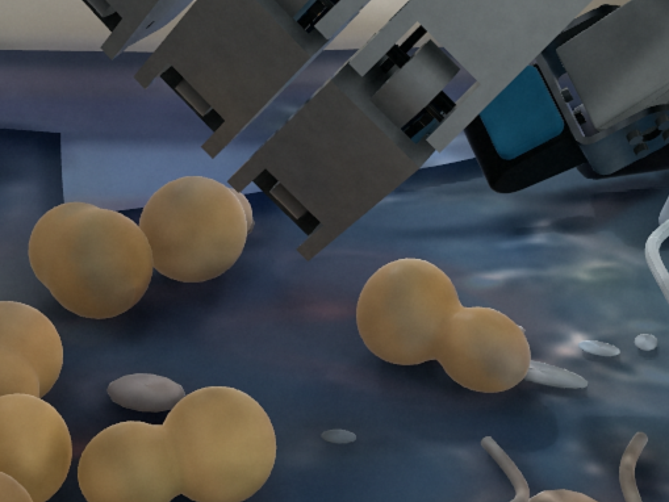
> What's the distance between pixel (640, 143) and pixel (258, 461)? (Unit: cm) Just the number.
13.1
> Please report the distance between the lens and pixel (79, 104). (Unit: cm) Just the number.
71.9
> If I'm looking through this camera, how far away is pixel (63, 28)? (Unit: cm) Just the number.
71.1
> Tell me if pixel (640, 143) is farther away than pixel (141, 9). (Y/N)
Y
